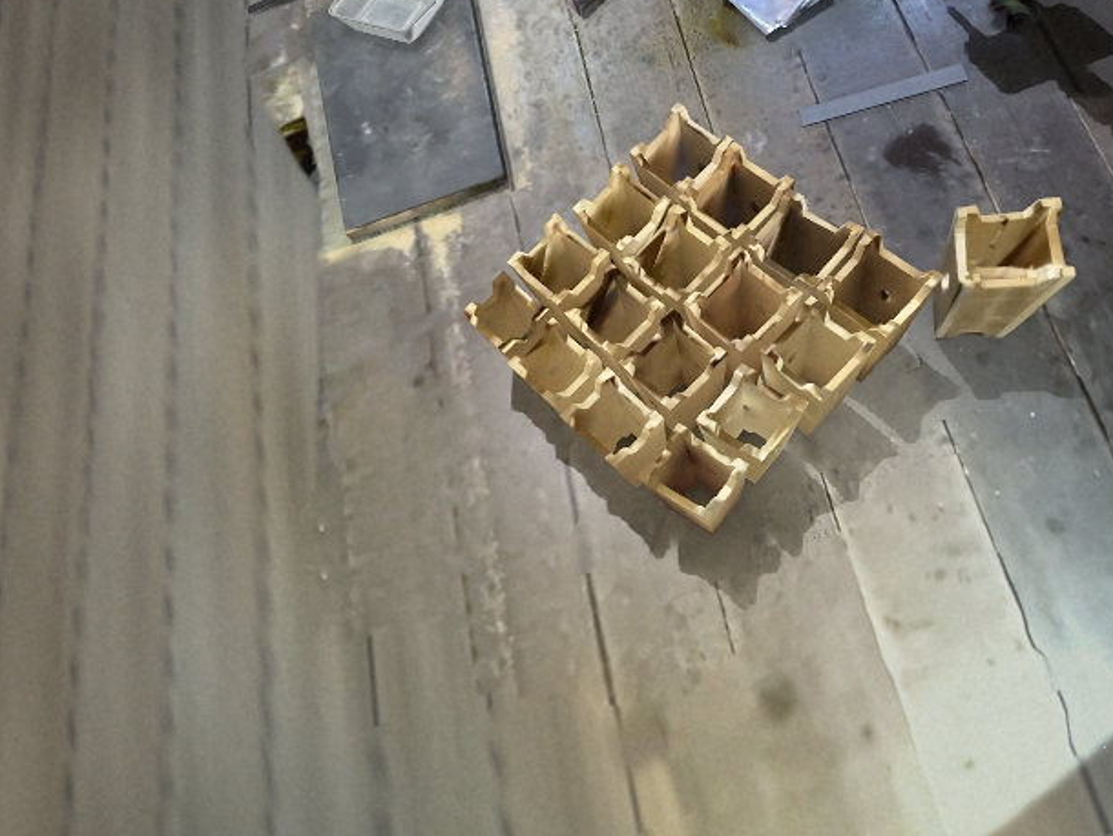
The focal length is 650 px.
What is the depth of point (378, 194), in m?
1.073
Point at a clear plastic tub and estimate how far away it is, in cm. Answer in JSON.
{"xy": [373, 10], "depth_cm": 119.7}
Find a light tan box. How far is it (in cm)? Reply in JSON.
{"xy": [980, 269], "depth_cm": 78.4}
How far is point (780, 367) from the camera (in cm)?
71.9
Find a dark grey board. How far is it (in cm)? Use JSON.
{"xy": [418, 135], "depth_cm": 108.9}
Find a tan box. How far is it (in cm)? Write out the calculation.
Pixel: (628, 411)
Edges: (598, 451), (643, 403)
Size in pixels = √((643 − 598)² + (451 − 403)²) = 66 px
True size ≈ 7.6 cm
Depth = focal length × true size ÷ size in pixels = 650 × 7.6 ÷ 66 = 74.8 cm
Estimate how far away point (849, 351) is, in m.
0.727
